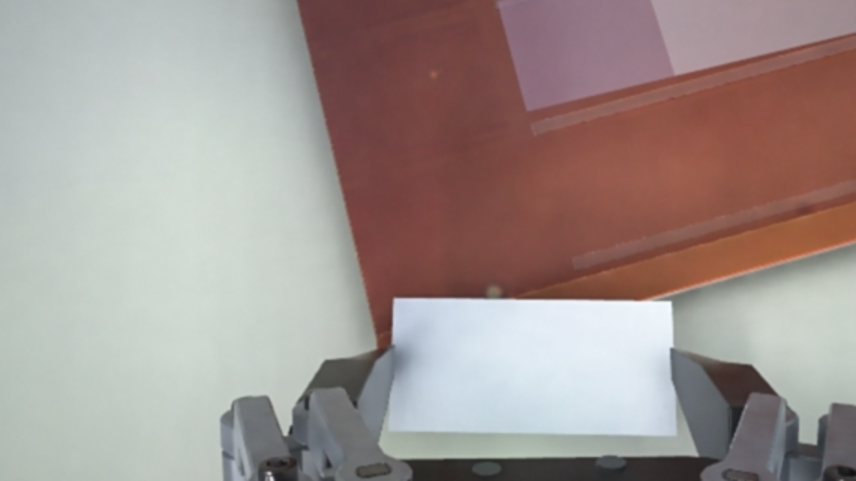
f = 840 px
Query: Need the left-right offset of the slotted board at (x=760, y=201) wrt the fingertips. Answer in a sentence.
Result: The left/right displacement of the slotted board relative to the tool tip is 73 mm right.
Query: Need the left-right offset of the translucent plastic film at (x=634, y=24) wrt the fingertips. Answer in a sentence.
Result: The left/right displacement of the translucent plastic film at (x=634, y=24) relative to the tool tip is 35 mm right.
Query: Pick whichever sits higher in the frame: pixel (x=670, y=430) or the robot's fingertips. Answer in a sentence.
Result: The robot's fingertips are higher in the frame.
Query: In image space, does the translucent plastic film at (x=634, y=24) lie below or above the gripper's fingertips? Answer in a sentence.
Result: The translucent plastic film at (x=634, y=24) appears above the gripper's fingertips in the photo.
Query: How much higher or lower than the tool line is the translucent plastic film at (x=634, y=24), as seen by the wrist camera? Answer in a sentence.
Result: The vertical component of the translucent plastic film at (x=634, y=24)'s offset from the gripper axis, in the wrist image, is 93 mm up.
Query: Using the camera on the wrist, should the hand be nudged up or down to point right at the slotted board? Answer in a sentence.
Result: Judging by the wrist camera, the tool tip reaches alignment with the slotted board by moving up.
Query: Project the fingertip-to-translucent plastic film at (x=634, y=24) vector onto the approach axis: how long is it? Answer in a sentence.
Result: The approach-axis offset between the TCP and the translucent plastic film at (x=634, y=24) is 59 mm.
